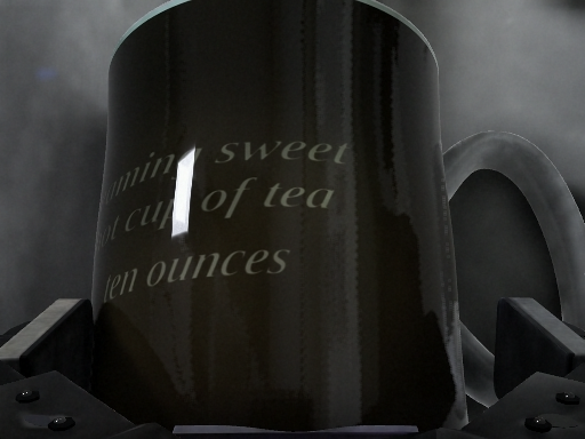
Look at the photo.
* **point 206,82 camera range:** 5.7 inches
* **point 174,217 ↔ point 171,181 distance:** 0.3 inches
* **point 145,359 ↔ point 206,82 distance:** 2.3 inches
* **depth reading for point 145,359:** 5.1 inches
